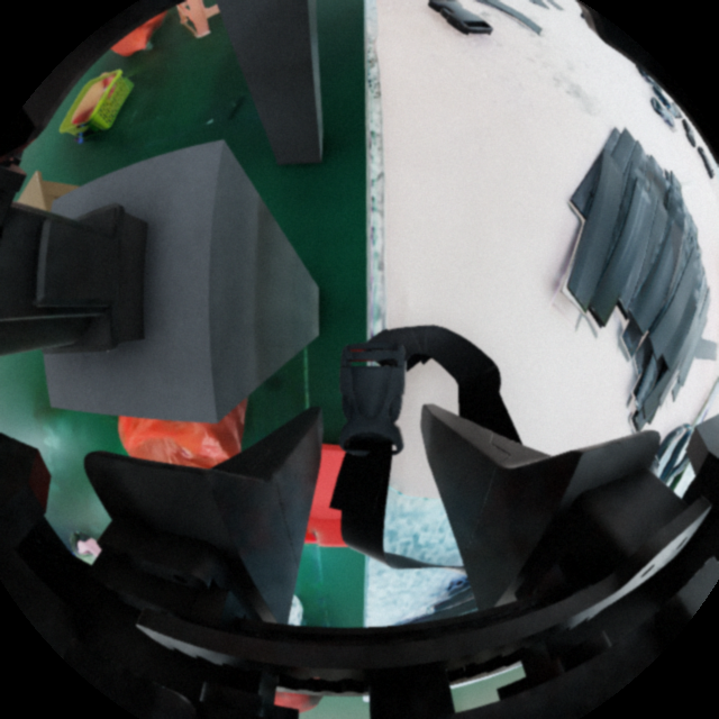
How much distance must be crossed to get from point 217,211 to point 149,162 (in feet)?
0.192

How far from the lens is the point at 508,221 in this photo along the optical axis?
11.7 cm

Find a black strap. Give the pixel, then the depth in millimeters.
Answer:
(652, 294), 116 millimeters

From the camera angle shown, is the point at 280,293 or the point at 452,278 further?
the point at 280,293

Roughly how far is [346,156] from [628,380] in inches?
37.43

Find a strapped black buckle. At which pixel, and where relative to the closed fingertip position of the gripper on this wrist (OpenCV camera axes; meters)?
(366, 401), offset (-0.002, -0.007, 0.001)

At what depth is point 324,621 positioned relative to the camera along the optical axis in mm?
1044

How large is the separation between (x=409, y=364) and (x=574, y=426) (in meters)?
0.115

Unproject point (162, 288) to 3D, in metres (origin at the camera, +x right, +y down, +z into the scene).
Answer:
(-0.093, -0.034, 0.112)

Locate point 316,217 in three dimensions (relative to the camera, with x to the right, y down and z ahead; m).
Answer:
(-0.131, -0.430, 0.801)

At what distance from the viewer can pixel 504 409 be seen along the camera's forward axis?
0.308 ft

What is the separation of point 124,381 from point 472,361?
0.553 ft

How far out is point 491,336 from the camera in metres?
0.124

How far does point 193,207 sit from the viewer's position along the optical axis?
4.25 inches

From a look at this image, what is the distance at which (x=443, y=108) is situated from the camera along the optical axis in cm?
10.6

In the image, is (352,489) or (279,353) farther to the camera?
(279,353)

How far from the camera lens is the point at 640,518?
2.5cm

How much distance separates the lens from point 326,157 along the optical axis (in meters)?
0.773

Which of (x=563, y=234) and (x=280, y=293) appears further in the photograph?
(x=280, y=293)
